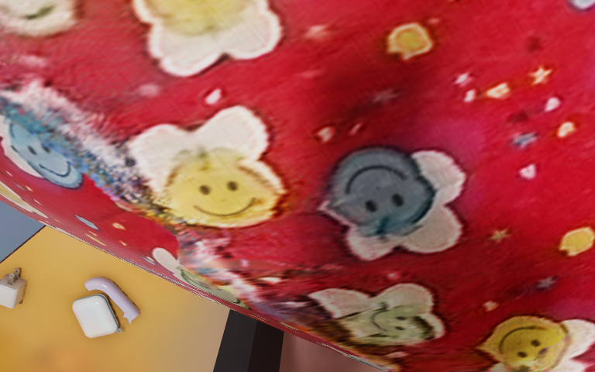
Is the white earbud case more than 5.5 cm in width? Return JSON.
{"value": false}

